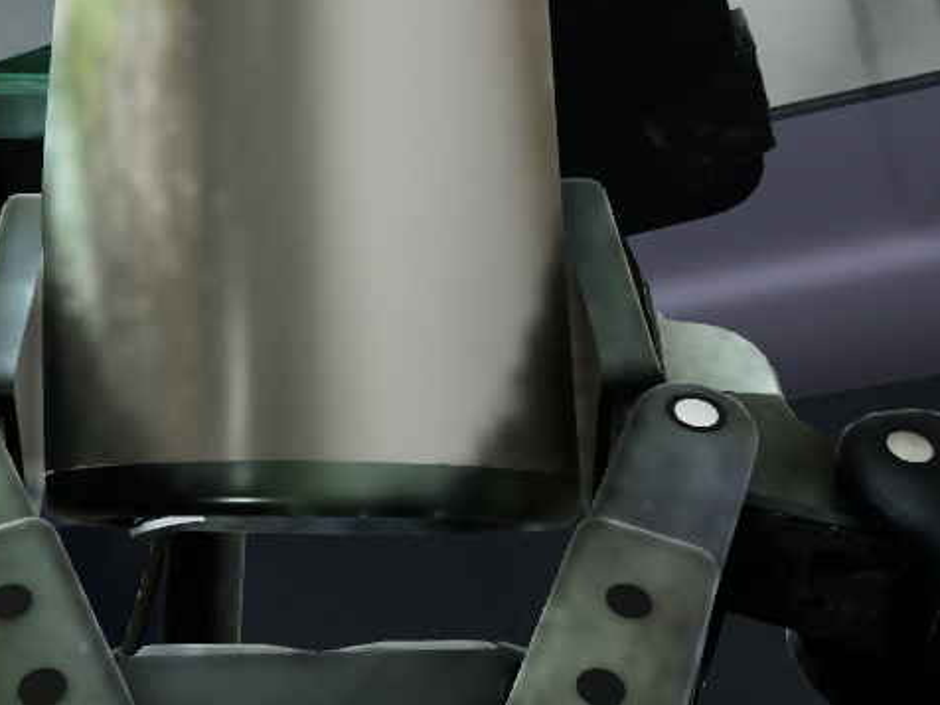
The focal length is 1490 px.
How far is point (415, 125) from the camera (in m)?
0.152
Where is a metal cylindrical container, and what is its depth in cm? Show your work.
Position in the image: (228, 137)
Edge pixels: (41, 185), (560, 178)
Size in the image = √((560 - 41)² + (185 - 178)²) = 519 px
True size ≈ 5.7 cm
Depth = focal length × true size / size in the image = 1490 × 5.7 / 519 = 16.4 cm
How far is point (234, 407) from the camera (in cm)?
14.2
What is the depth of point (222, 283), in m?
0.146
